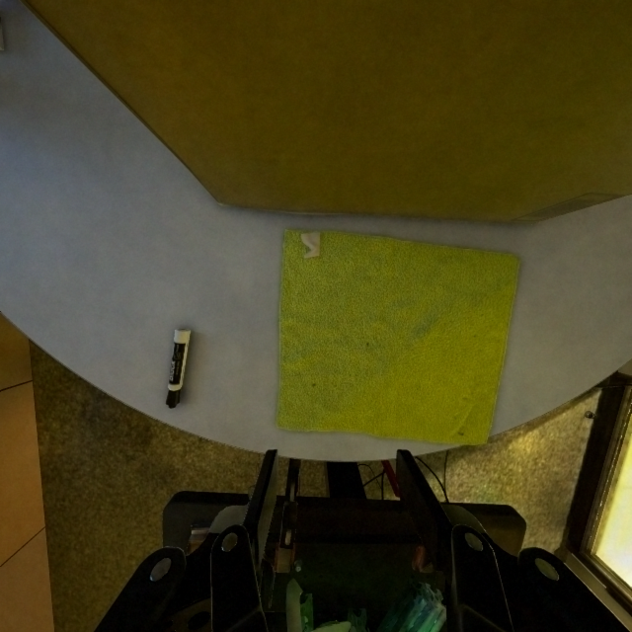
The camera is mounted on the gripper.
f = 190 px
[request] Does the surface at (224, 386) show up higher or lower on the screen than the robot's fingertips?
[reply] higher
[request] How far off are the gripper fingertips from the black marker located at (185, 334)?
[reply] ~262 mm
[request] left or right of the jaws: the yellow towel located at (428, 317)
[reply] right
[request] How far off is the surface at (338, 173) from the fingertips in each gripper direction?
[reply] right: 9 mm, up: 214 mm, forward: 99 mm
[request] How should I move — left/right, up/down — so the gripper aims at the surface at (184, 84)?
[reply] left: 90 mm, up: 219 mm
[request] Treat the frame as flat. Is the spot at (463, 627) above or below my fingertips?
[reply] below
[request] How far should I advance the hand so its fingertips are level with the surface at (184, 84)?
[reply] ~23 mm
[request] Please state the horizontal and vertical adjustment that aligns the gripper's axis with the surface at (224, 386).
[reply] left: 157 mm, down: 50 mm
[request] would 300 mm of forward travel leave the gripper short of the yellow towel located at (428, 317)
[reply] no
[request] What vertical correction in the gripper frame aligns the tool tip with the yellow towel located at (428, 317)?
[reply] up: 59 mm
